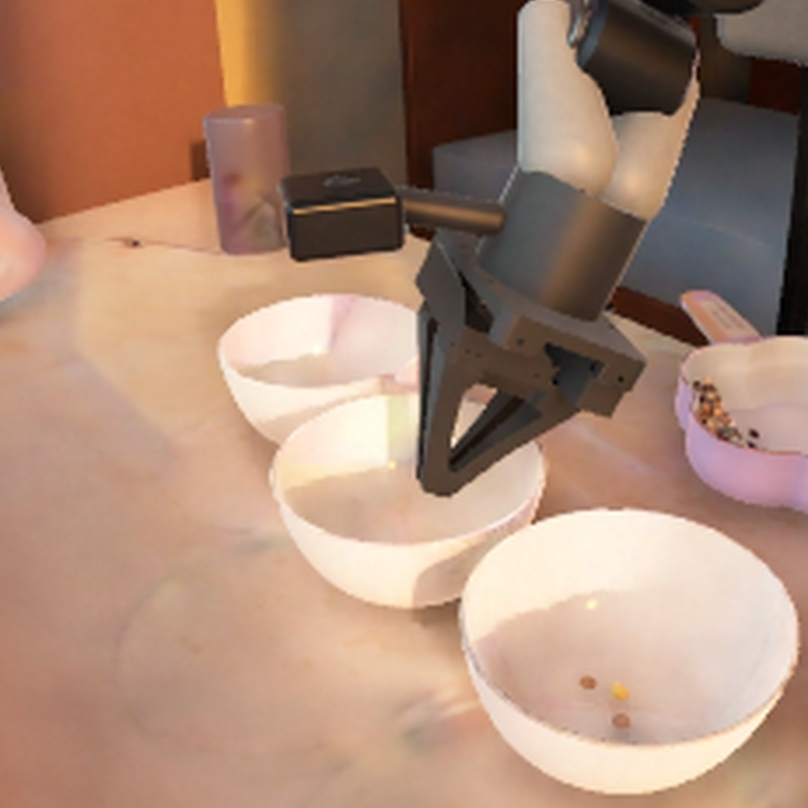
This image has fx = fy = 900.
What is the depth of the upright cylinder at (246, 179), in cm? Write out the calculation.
Physical size: about 13.3 cm
Edges: (246, 104), (246, 255)
Size in pixels = 255 - 104 = 151 px
Distance from the camera = focal length * physical size / size in pixels = 900 * 13.3 / 151 = 79.3 cm
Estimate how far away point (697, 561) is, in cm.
32.4
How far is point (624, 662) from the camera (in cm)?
33.1
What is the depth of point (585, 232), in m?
0.32
